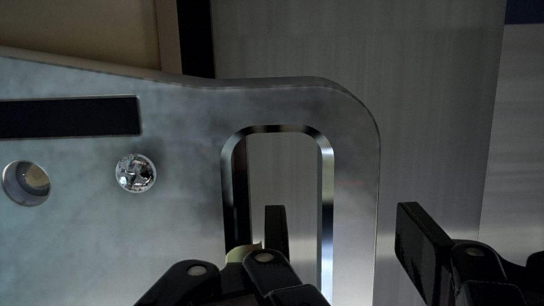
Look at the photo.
Operator: Is pixel (177, 71) right of the gripper or left of it?
Robot: Going by the photo, left.
Operator: How far forward is pixel (162, 51), measured from the fingertips along where the gripper points? (Unit: millimetres)
Robot: I'd say 6 millimetres.
Operator: If the gripper moves 50 millimetres in the direction it points, is it still short of pixel (177, 71), or not?
Robot: no
Operator: sideways + vertical offset from gripper axis to pixel (162, 51)
(Unit: millimetres)
Robot: Just 64 millimetres to the left and 63 millimetres up.
Operator: In the hand cam, gripper up or down to aim squarely at pixel (177, 71)?
Robot: Shift up, then it points at pixel (177, 71).
